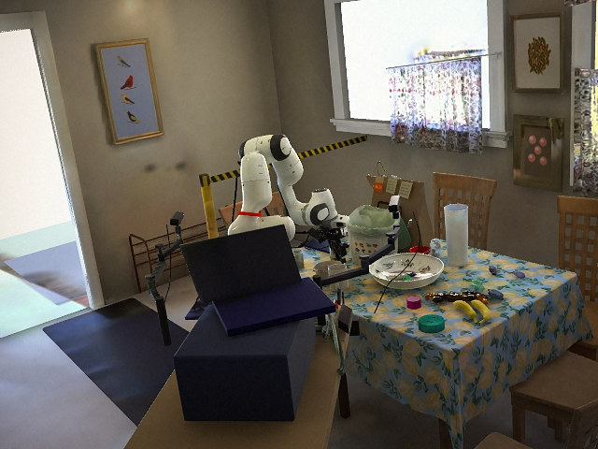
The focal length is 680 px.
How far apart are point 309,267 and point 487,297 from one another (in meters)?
0.93

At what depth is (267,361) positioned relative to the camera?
196.2 cm

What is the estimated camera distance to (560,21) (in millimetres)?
3519

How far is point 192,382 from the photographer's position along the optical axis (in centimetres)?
202.7

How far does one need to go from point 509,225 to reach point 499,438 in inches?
80.21

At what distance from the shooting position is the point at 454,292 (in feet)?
9.26

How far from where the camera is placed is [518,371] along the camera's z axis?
2688 mm

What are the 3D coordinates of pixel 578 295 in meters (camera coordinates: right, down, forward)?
(1.208, 0.305, 2.920)

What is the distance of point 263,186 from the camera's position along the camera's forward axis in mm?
2538

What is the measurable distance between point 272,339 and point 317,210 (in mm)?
896

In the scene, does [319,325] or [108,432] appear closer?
[319,325]

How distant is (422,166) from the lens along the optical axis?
15.161ft

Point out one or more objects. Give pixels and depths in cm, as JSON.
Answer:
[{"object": "chair", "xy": [484, 189], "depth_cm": 371.8}, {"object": "laptop", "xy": [257, 272], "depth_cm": 232.1}, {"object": "barrier post", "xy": [208, 208], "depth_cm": 423.8}, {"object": "snack wrapper", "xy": [456, 296], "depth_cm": 277.2}]

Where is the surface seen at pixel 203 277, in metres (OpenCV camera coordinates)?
(-0.321, 0.177, 2.266)

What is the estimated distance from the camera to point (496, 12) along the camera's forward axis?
12.504 ft

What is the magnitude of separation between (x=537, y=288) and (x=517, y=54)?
1569mm

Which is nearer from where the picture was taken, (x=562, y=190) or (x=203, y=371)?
(x=203, y=371)

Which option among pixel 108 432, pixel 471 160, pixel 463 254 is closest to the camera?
pixel 463 254
